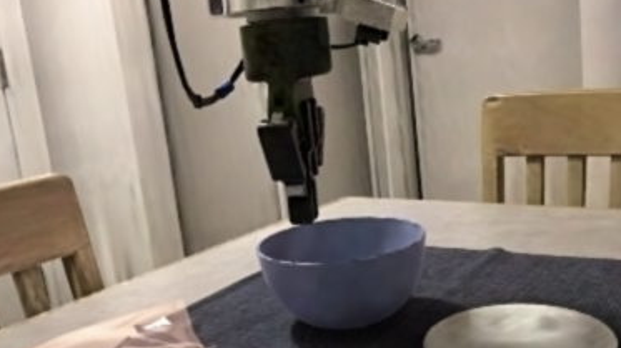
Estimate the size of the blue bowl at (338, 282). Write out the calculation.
Real size ≈ 13.2 cm
Opposite edges: (266, 281), (422, 266)
Apparent size = sqrt((422 - 266)^2 + (281 - 266)^2) = 157 px
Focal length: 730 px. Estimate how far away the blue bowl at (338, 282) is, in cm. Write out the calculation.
Distance from the camera = focal length * real size / apparent size = 730 * 13.2 / 157 = 61.4 cm
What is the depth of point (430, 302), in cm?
67.0
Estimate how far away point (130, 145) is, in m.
2.331
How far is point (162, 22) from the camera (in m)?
2.417
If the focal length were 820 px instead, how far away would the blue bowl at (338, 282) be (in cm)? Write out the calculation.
Distance from the camera = focal length * real size / apparent size = 820 * 13.2 / 157 = 68.9 cm
